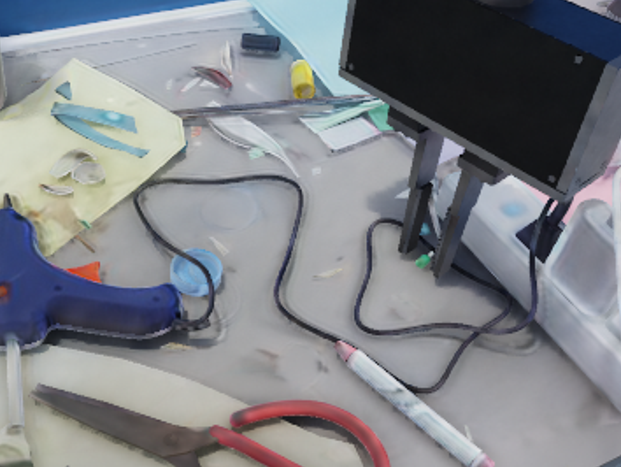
Query: How far does the camera sit from the spot at [102, 92], in centimeters? Answer in JSON.
Result: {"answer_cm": 61.2}
Query: How far does the camera sit from the red handled scissors at [95, 415], in centimeters? Answer in JSON.
Result: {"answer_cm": 40.8}
Query: What's the camera's distance to the yellow paper sheet at [28, 144], in centimeters? Answer in JSON.
Result: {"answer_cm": 55.8}
Query: Is the spot at [479, 120] more in the foreground than the blue ribbon strip at [109, 143]? Answer in JSON.
Result: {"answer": true}
Query: Depth to the spot at [481, 46], please. (in centimeters) Answer in JSON.
Result: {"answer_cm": 42.1}
Query: Estimate the distance from the camera to the spot at [355, 129]. (in centimeters) Answer in JSON.
Result: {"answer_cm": 64.3}
Query: Not the pixel distance, the real one: how far is the blue ribbon strip at [109, 143] from the yellow paper sheet at [28, 144], in centimeters? Answer in JSON.
Result: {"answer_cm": 5.7}
Query: I'd like the distance from the camera to the spot at [18, 273]. (in centimeters) Answer in JSON.
Result: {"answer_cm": 45.0}
